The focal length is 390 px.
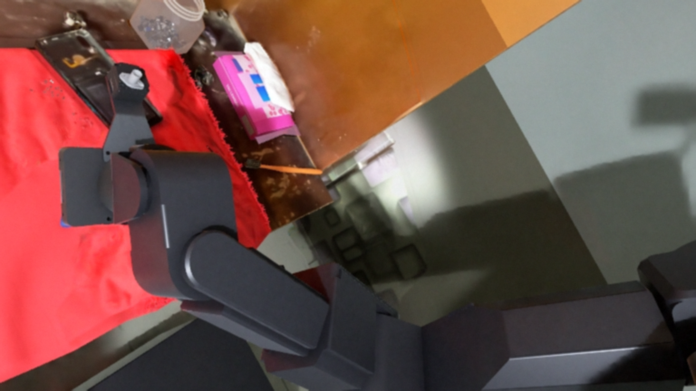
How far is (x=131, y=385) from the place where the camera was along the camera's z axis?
2.211 ft

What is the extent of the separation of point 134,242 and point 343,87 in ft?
1.72

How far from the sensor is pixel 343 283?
1.278 ft

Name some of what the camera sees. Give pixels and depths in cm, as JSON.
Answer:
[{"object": "pink tissue pack", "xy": [238, 79], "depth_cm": 70.2}, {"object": "orange toothbrush", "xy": [251, 162], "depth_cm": 66.9}]

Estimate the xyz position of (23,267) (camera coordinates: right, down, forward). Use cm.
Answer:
(-32.1, 7.1, 38.1)

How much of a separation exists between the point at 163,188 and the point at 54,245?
0.25m

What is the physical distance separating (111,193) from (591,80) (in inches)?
39.31

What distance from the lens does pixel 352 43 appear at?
697mm

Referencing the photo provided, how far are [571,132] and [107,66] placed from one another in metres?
0.98

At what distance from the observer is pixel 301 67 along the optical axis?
768 millimetres

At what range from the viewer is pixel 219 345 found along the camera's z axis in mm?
815

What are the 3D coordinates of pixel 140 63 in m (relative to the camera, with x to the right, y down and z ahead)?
(-0.310, -0.198, 0.578)

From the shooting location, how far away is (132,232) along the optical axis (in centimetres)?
28.9

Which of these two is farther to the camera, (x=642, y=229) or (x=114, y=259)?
(x=642, y=229)

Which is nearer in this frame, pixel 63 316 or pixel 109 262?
pixel 63 316

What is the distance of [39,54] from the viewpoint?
479mm

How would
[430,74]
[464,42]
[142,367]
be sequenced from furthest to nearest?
[142,367] > [430,74] > [464,42]

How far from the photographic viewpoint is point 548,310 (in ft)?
1.15
